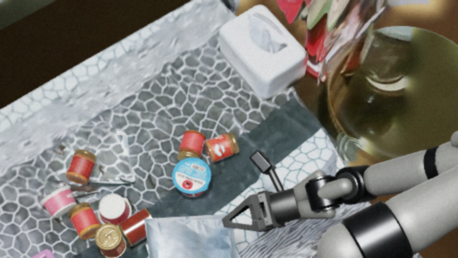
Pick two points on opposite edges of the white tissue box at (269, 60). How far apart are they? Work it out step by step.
Physical size ≈ 19.9 cm
Edge pixels: (234, 18), (291, 86)
Size in the image = √((291 - 234)² + (86 - 18)²) = 89 px
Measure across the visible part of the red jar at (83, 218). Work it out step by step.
Physical size ≈ 6.8 cm
Edge pixels: (78, 208), (93, 237)
Size in the image = √((93 - 78)² + (237 - 208)²) = 33 px
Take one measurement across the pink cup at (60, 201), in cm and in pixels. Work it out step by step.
Physical size ≈ 6.0 cm
Edge pixels: (47, 210), (72, 194)
Size in the image = √((72 - 47)² + (210 - 194)²) = 30 px
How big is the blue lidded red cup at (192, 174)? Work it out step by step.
Physical size ≈ 8.1 cm
Edge pixels: (178, 189), (205, 162)
Size in the image = √((205 - 178)² + (189 - 162)²) = 38 px
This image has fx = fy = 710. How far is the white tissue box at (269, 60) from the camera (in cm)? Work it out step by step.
Depth = focal length × physical size / size in the image = 710 × 19.9 / 89 = 158.8 cm
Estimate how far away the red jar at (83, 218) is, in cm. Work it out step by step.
Depth = focal length × physical size / size in the image = 710 × 6.8 / 33 = 146.3 cm
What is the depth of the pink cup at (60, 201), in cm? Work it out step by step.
Depth = focal length × physical size / size in the image = 710 × 6.0 / 30 = 142.0 cm
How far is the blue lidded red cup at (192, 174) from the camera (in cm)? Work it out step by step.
Depth = focal length × physical size / size in the image = 710 × 8.1 / 38 = 151.3 cm
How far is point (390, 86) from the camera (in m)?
1.598
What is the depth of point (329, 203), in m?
1.194
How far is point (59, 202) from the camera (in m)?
1.431
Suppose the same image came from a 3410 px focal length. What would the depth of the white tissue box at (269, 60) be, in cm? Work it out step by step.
Depth = focal length × physical size / size in the image = 3410 × 19.9 / 89 = 762.5 cm
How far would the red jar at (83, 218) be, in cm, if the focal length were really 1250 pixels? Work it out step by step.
Depth = focal length × physical size / size in the image = 1250 × 6.8 / 33 = 257.6 cm
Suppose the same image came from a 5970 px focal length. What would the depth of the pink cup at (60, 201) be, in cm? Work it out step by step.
Depth = focal length × physical size / size in the image = 5970 × 6.0 / 30 = 1194.0 cm
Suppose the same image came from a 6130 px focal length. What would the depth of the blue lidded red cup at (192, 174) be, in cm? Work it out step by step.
Depth = focal length × physical size / size in the image = 6130 × 8.1 / 38 = 1306.7 cm
